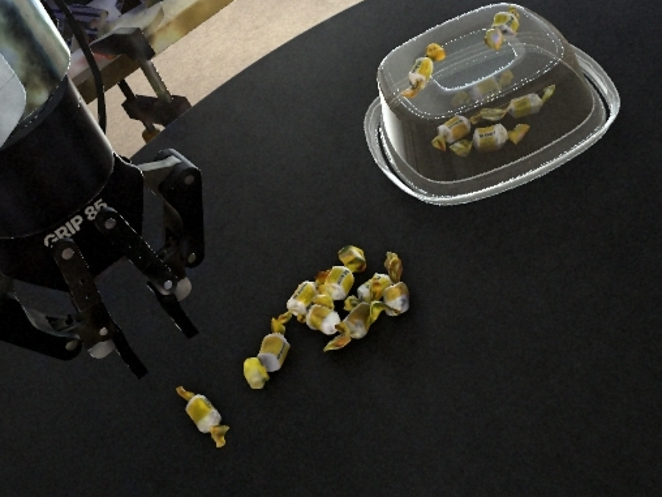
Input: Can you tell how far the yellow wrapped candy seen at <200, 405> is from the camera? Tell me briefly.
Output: About 559 mm.
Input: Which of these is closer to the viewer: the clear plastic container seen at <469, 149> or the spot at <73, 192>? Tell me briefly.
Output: Going with the spot at <73, 192>.
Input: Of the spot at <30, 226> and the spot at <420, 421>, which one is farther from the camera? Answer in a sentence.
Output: That would be the spot at <420, 421>.
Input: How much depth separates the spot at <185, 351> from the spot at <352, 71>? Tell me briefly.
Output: Around 190 mm, I think.
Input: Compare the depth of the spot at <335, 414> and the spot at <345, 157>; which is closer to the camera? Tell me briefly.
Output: The spot at <335, 414>, I think.
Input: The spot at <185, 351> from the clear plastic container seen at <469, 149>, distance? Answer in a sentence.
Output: I'd say 244 mm.
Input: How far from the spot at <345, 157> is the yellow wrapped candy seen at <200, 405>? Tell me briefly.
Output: Best guess: 254 mm.
